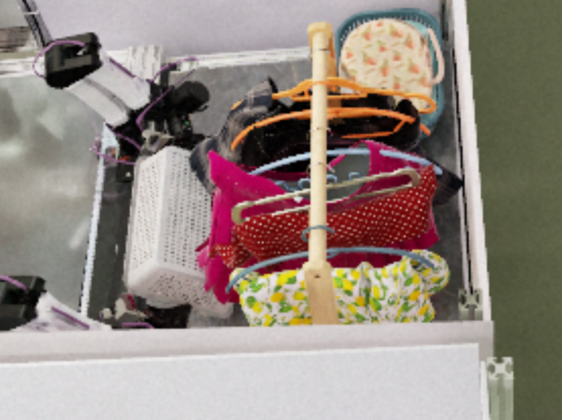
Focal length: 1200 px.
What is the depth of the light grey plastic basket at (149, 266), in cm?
268.8
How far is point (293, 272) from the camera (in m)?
2.197
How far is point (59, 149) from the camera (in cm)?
297.6
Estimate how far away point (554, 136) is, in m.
3.636
